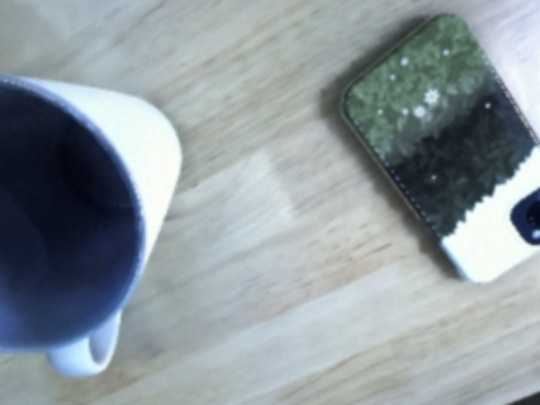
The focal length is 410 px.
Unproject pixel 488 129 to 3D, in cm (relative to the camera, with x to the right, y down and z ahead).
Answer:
(11.7, -4.0, 23.4)

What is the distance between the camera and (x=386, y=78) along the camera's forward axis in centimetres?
22.3

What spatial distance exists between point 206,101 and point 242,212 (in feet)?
0.224

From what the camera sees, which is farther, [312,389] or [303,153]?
[312,389]

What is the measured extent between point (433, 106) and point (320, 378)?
0.615ft

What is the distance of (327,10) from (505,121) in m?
0.113

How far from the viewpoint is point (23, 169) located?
187mm

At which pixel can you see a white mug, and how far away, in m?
(12, 246), 0.161 m

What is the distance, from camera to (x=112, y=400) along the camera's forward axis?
10.93 inches

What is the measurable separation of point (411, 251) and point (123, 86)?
0.647 feet

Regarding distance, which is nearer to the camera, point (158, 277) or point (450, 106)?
point (450, 106)

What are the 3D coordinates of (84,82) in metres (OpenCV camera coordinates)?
(-0.104, -0.066, 0.222)

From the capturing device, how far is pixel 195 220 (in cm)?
24.7

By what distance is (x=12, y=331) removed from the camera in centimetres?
12.7

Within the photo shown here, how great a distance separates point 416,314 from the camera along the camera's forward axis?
0.275 meters

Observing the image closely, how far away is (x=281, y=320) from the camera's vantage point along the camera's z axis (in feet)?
0.885

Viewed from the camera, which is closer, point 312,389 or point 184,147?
point 184,147

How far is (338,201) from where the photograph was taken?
0.823 ft
